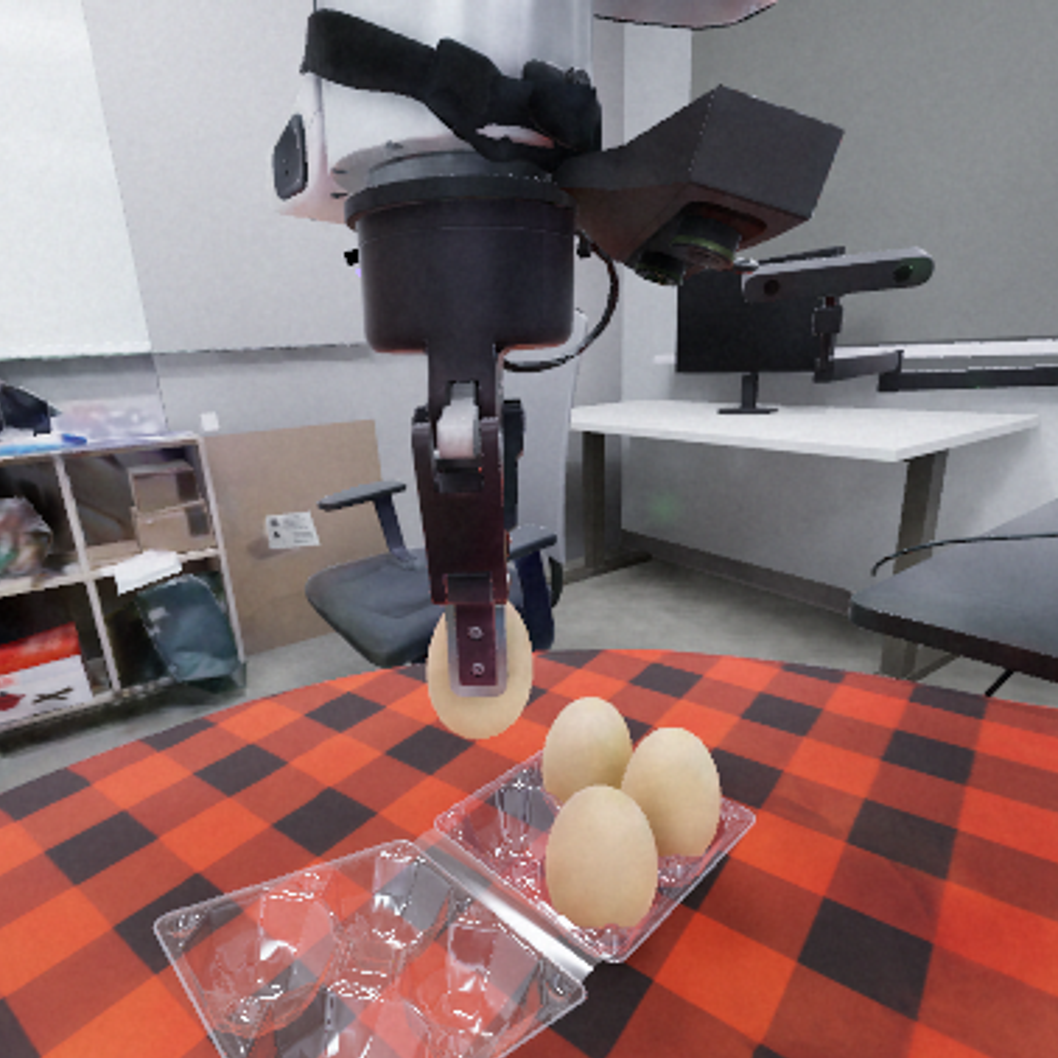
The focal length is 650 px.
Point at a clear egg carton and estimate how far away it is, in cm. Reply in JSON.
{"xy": [340, 992], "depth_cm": 20.6}
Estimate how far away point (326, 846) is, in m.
0.331
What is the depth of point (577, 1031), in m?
0.234
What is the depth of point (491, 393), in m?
0.200
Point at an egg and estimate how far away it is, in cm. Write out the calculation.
Position in the image: (603, 829)
Edge pixels: (546, 856), (657, 856)
Apparent span = 657 - 546 = 111 px
True span: about 4.2 cm
Depth = focal length * true span / apparent span = 650 * 4.2 / 111 = 24.6 cm
